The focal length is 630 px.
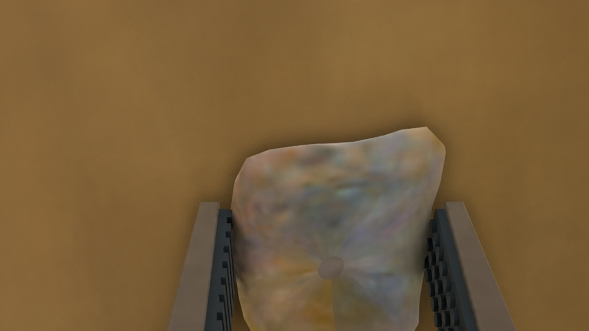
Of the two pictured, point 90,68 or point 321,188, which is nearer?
point 321,188

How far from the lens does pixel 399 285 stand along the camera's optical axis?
147 mm

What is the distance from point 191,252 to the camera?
0.129 meters

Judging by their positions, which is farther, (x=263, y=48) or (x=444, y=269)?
(x=263, y=48)

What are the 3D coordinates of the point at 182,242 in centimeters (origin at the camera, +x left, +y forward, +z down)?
(2.9, 16.1, 2.0)

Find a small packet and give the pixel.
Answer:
(328, 214)

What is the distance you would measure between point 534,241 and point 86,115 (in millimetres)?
117

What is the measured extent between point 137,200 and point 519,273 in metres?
0.100

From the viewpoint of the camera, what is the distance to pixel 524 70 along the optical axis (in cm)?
15.2

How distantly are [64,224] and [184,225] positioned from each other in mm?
31

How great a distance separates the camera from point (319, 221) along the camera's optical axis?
13.3cm

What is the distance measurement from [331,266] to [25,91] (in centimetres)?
8.5

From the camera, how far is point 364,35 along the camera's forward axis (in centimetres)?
15.0

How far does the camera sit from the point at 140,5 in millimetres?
148

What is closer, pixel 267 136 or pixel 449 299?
pixel 449 299

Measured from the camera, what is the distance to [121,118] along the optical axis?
154mm

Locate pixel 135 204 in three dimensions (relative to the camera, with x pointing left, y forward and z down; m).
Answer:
(0.040, 0.159, 0.010)

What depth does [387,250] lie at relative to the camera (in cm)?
14.0
